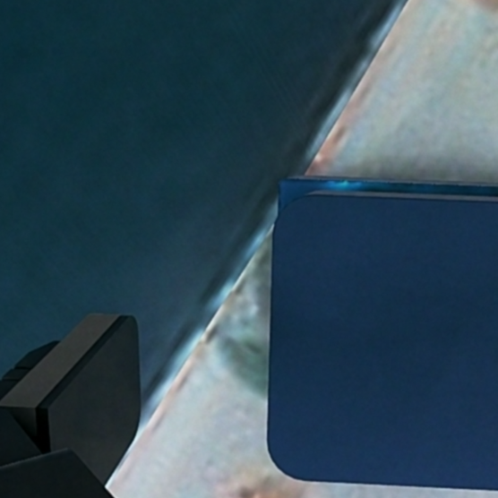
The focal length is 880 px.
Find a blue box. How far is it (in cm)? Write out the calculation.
Pixel: (433, 337)
Opposite edges: (410, 486), (423, 180)
Size in pixels = √((423 - 410)² + (486 - 180)²) = 306 px
Physical size ≈ 6.5 cm
Depth = focal length × physical size / size in pixels = 880 × 6.5 / 306 = 18.7 cm
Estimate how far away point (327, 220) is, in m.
0.17
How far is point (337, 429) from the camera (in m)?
0.18
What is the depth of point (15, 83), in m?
0.23
